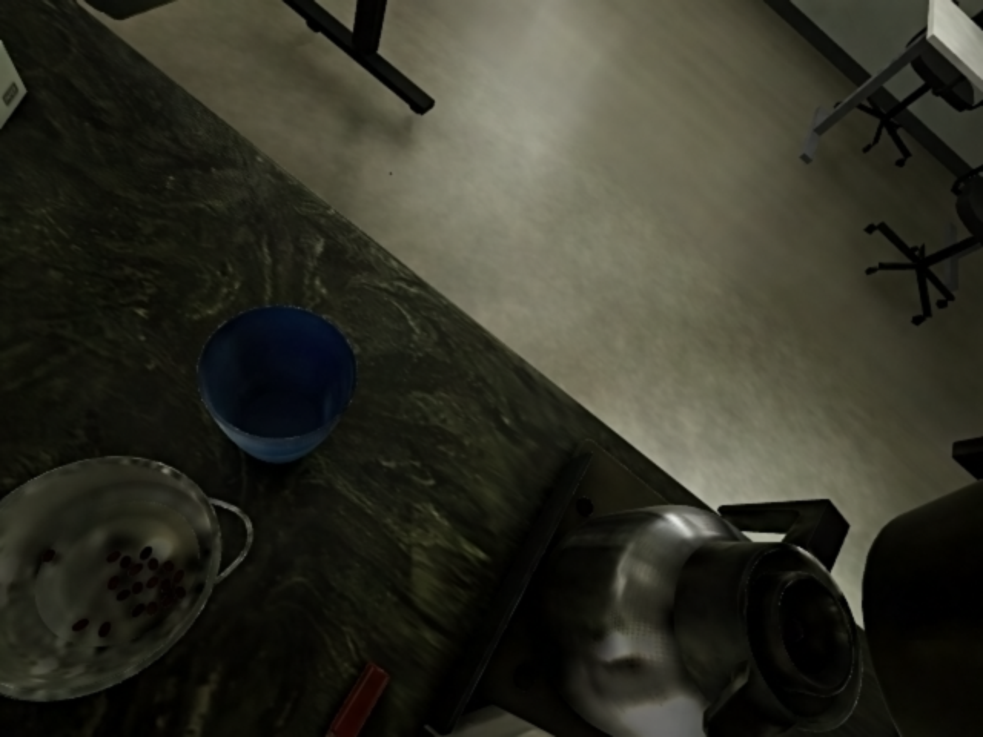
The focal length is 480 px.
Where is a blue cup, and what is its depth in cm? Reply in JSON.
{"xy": [306, 383], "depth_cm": 37.4}
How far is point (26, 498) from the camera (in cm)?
26.9
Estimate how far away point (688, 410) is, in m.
1.742
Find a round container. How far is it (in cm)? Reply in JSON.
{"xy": [77, 518], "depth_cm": 31.1}
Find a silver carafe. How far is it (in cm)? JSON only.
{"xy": [757, 644], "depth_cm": 26.3}
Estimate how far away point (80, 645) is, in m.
0.289
